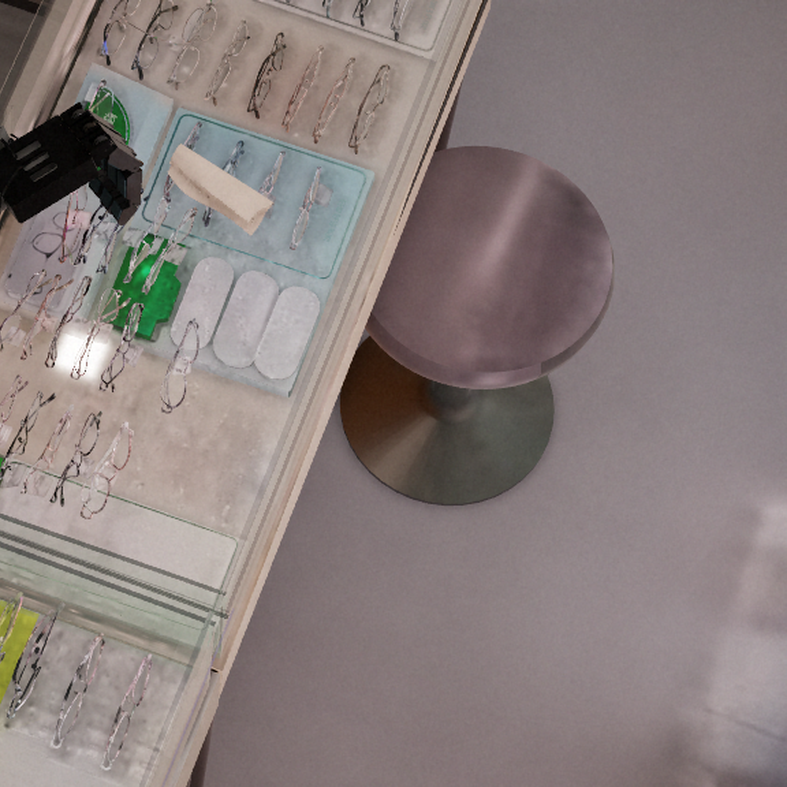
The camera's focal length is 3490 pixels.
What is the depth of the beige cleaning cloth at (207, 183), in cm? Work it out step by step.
Physical size ≈ 14.6 cm
Endpoints: (170, 160), (262, 218)
Size in the image = √((262 - 170)² + (218 - 160)²) = 109 px
Distance = focal length × physical size / size in the image = 3490 × 14.6 / 109 = 467.5 cm
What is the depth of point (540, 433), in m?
5.493
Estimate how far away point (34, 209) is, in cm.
440.5
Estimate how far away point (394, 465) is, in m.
5.455
